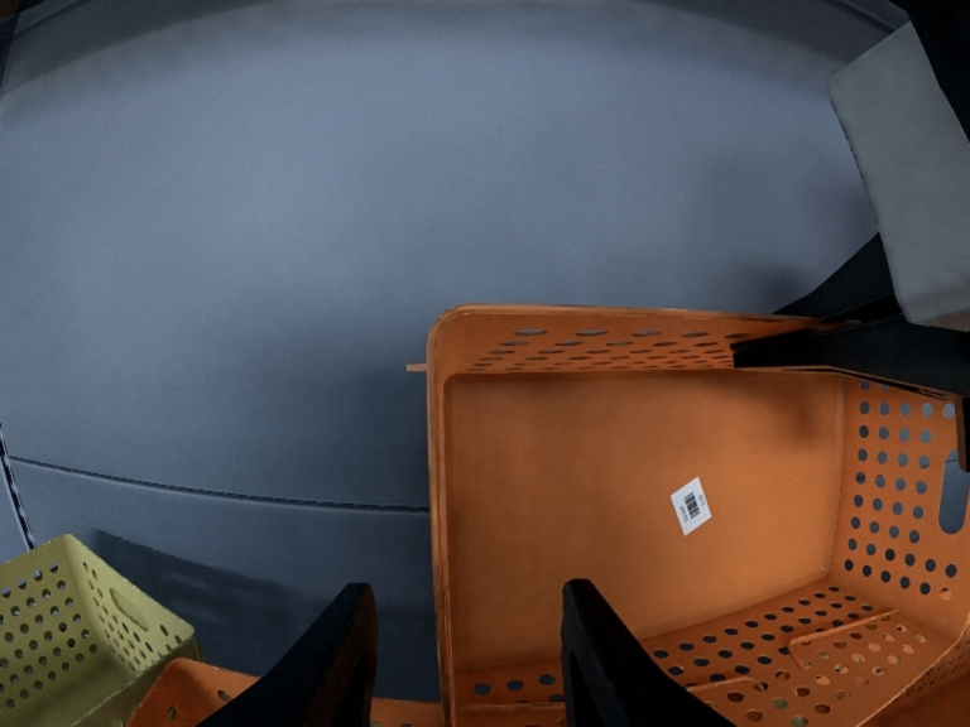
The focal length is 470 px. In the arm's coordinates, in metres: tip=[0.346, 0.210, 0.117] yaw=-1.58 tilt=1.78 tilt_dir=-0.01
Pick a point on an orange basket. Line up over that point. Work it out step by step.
Orange basket: at (736, 520)
Where the gripper would land: below the picture
Error right in the picture ≈ 0.147 m
Error up in the picture ≈ 0.120 m
Picture right, in the arm's axes = (cos(yaw), sin(yaw)) = (cos(-1.58), sin(-1.58)) = (-0.009, -1.000)
Picture up, in the arm's axes = (-sin(yaw), cos(yaw)) = (1.000, -0.009)
Move = error right * picture right + error up * picture up = 0.147 * (-0.009, -1.000) + 0.120 * (1.000, -0.009) = (0.119, -0.148) m
Target = tip + move = (0.346, 0.210) + (0.119, -0.148) = (0.465, 0.062) m
Distance to move = sqrt(0.119^2 + (-0.148)^2) = 0.190 m
Lined up before moving (within 0.02 m)? 0.190 >= 0.02, so no
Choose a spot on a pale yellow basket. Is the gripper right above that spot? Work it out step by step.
Pale yellow basket: at (82, 696)
Where the gripper would land: below the picture
Error right in the picture ≈ -0.290 m
Error up in the picture ≈ 0.069 m
Picture right, in the arm's axes = (cos(yaw), sin(yaw)) = (cos(-1.58), sin(-1.58)) = (-0.009, -1.000)
Picture up, in the arm's axes = (-sin(yaw), cos(yaw)) = (1.000, -0.009)
Move = error right * picture right + error up * picture up = -0.290 * (-0.009, -1.000) + 0.069 * (1.000, -0.009) = (0.072, 0.289) m
Target = tip + move = (0.346, 0.210) + (0.072, 0.289) = (0.418, 0.499) m
Distance to move = sqrt(0.072^2 + 0.289^2) = 0.298 m
Lined up (within 0.02 m)? 0.298 >= 0.02, so no
